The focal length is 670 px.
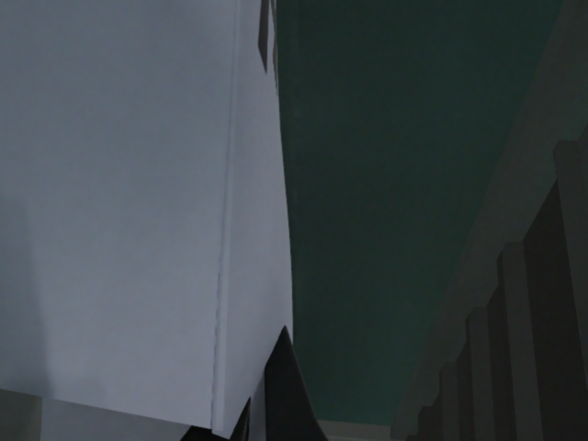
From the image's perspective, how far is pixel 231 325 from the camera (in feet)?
0.32

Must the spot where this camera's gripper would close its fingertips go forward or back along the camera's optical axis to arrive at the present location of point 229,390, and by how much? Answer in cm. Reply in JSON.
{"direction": "back", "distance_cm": 4.0}

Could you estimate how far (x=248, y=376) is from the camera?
4.21 inches

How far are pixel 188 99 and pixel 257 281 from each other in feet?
0.11

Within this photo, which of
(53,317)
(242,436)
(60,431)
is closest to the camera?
(53,317)

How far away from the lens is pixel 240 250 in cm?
10.3

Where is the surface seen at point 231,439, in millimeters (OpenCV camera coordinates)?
(-9, 32, 97)

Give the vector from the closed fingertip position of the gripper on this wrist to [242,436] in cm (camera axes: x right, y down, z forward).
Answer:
(-0.2, 0.7, -3.9)

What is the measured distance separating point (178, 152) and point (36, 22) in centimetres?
2.4

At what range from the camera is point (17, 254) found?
2.82 inches

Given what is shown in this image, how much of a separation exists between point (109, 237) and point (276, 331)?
0.05 m

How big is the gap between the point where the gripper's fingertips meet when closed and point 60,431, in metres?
0.10

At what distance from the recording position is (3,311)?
70mm

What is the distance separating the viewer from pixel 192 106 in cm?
9.3

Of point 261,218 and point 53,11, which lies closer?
point 53,11

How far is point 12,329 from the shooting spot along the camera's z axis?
0.07 m

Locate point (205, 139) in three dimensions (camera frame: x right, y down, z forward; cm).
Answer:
(-1.2, -1.1, 9.4)

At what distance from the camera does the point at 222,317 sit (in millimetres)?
94

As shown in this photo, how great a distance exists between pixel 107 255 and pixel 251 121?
0.04 metres

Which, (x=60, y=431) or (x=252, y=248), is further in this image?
(x=60, y=431)

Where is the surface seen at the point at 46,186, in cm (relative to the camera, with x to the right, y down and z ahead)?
(-2.8, -0.4, 7.5)

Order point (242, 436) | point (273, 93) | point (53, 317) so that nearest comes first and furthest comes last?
1. point (53, 317)
2. point (242, 436)
3. point (273, 93)

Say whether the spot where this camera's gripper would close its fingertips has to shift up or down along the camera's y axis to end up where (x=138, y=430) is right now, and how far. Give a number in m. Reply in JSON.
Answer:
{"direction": "down", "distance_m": 0.036}

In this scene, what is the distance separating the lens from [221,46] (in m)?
0.10

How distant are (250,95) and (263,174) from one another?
15 millimetres

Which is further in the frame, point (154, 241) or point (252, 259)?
point (252, 259)
